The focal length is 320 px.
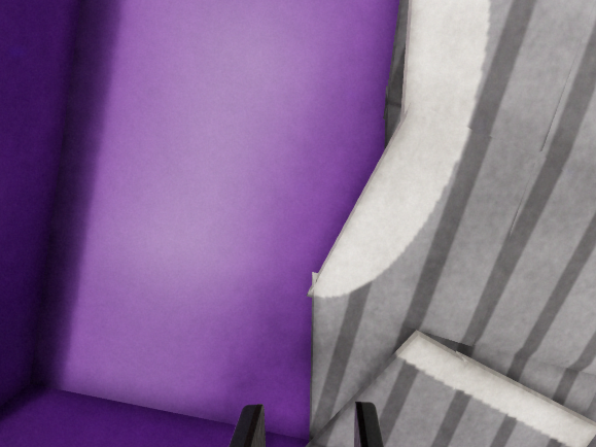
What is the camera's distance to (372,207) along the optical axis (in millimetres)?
130

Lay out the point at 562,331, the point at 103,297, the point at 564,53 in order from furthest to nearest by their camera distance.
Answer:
the point at 103,297, the point at 562,331, the point at 564,53

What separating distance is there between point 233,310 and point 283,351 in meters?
0.03

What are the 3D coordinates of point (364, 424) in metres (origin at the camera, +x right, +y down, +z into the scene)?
(0.019, 0.057, 0.088)

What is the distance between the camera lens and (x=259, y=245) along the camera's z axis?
0.478 feet

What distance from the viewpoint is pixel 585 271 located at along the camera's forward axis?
0.12 m

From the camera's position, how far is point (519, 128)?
0.11m

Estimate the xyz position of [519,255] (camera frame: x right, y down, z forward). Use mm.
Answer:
(89, 13, 121)

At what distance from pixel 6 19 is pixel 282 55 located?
8.4 centimetres

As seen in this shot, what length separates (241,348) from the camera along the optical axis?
154 millimetres

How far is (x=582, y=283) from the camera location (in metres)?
0.12

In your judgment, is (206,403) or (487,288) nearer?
(487,288)

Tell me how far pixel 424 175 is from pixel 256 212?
71 millimetres

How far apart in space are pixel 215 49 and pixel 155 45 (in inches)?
0.89

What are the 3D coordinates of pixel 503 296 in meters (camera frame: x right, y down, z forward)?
(0.086, 0.030, 0.126)

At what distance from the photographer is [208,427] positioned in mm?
157

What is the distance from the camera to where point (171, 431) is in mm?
151

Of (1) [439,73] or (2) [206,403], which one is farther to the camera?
(2) [206,403]

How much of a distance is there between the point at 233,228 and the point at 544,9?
0.14 m

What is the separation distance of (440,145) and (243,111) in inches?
3.11

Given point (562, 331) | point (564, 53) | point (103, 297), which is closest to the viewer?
point (564, 53)

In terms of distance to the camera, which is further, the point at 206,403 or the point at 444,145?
the point at 206,403

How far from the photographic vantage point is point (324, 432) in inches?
5.93
